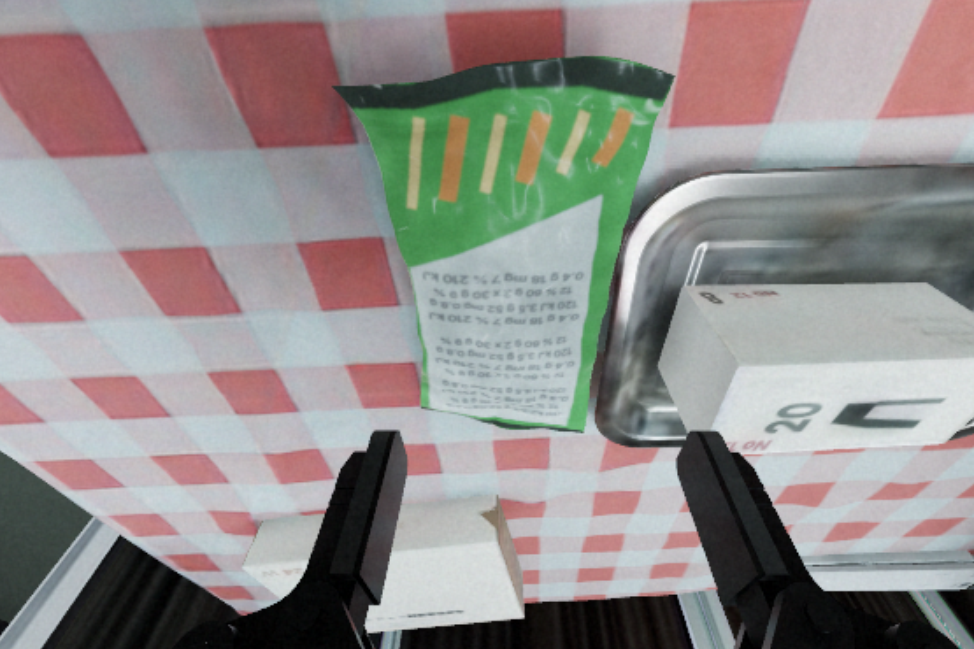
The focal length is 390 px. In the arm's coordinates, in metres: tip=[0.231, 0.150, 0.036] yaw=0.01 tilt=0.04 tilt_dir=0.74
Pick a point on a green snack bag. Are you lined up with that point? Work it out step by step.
Green snack bag: pixel (527, 144)
Where the gripper would land: (531, 334)
Gap right in the picture ≈ -0.004 m
Gap up in the picture ≈ 0.073 m
Picture right, in the arm's axes = (cos(yaw), sin(yaw)) = (cos(0.01), sin(0.01)) = (1.000, 0.010)
Picture up, in the arm's axes = (-sin(yaw), cos(yaw)) = (-0.010, 1.000)
Move = gap right * picture right + gap up * picture up = -0.004 * (1.000, 0.010) + 0.073 * (-0.010, 1.000) = (-0.005, 0.073) m
New position = tip + move = (0.231, 0.150) + (-0.005, 0.073) = (0.226, 0.223) m
Distance to move = sqrt((-0.005)^2 + 0.073^2) = 0.073 m
Lined up (within 0.02 m)? 0.073 >= 0.02, so no
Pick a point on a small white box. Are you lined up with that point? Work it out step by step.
Small white box: pixel (927, 390)
Where the gripper would land: (531, 334)
Gap right in the picture ≈ 0.165 m
Gap up in the picture ≈ -0.021 m
Picture right, in the arm's axes = (cos(yaw), sin(yaw)) = (cos(0.01), sin(0.01)) = (1.000, 0.010)
Picture up, in the arm's axes = (-sin(yaw), cos(yaw)) = (-0.010, 1.000)
Move = gap right * picture right + gap up * picture up = 0.165 * (1.000, 0.010) + (-0.021) * (-0.010, 1.000) = (0.165, -0.019) m
New position = tip + move = (0.231, 0.150) + (0.165, -0.019) = (0.396, 0.131) m
Distance to move = sqrt(0.165^2 + (-0.019)^2) = 0.166 m
Lined up (within 0.02 m)? 0.166 >= 0.02, so no
